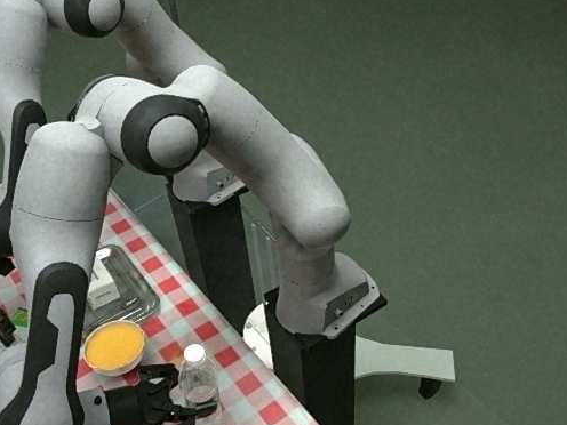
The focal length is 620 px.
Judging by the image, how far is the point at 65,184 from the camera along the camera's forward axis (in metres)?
0.782

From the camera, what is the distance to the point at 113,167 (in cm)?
84.4

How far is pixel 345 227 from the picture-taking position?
3.296 feet

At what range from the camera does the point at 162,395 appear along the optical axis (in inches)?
39.97

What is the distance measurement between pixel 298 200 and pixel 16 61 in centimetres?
50.0

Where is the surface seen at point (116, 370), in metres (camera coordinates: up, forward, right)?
(-0.295, 1.189, -0.310)

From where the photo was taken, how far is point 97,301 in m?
1.350

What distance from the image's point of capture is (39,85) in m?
1.078

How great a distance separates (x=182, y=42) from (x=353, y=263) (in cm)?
57.7

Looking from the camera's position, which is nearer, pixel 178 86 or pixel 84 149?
pixel 84 149

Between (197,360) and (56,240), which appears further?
(197,360)

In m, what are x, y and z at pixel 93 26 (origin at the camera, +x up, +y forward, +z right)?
(0.307, 1.061, -0.313)

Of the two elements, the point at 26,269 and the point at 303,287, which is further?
the point at 303,287

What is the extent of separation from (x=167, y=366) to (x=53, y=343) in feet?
0.988

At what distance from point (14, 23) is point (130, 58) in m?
0.403

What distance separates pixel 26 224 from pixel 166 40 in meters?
0.600

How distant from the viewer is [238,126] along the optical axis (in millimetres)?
894

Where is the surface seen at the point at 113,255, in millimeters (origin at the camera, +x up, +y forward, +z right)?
(-99, 1472, -389)

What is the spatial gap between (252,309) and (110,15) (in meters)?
1.085

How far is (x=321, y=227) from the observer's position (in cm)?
97.8

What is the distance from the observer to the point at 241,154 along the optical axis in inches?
36.43

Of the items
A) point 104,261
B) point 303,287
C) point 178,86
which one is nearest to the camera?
point 178,86

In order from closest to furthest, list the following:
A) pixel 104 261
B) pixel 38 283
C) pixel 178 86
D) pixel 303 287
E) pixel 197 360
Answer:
pixel 38 283 → pixel 178 86 → pixel 197 360 → pixel 303 287 → pixel 104 261
